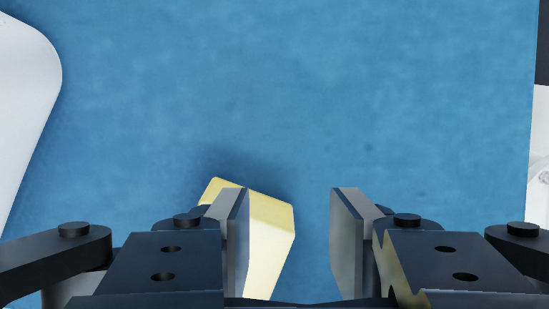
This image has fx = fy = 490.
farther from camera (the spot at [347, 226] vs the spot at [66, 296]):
the spot at [347, 226]
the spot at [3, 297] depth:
0.065 metres
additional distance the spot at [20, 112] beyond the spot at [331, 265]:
0.215 metres
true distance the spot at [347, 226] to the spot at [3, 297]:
0.066 metres
